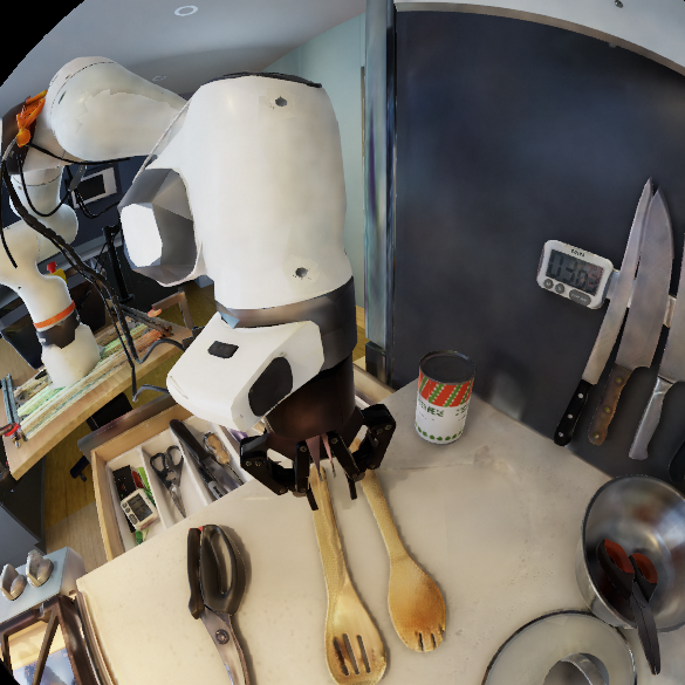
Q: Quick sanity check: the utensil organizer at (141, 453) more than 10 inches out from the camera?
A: yes
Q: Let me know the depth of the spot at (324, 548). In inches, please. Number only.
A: 12.3
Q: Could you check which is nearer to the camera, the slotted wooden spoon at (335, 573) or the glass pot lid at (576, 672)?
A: glass pot lid
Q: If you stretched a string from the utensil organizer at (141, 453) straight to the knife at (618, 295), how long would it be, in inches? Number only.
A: 33.7
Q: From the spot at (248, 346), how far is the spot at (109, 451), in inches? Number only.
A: 26.0
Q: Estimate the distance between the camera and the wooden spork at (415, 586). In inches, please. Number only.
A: 10.4
